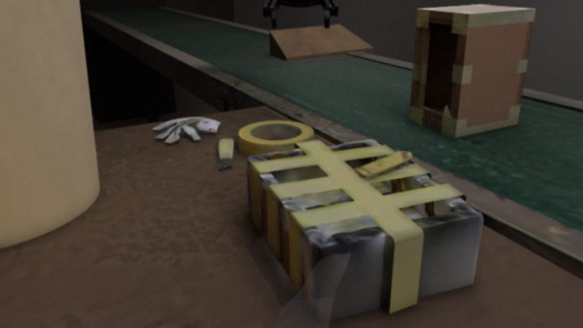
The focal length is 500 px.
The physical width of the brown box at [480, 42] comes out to 6.8 in.
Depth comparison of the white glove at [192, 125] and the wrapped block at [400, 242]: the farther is the white glove.
